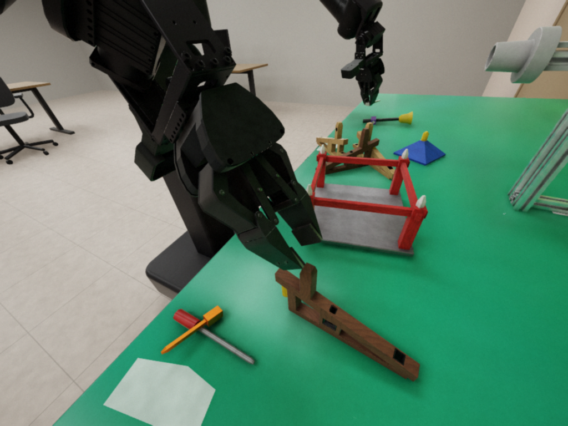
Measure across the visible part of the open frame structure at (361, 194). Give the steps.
True span ≈ 16.4 cm
Edge pixels: (307, 186), (425, 205)
Span in pixels = sqrt((425 - 307)^2 + (205 - 186)^2) = 120 px
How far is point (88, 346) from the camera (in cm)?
105.7
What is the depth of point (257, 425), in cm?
21.1
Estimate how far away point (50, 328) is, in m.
1.137
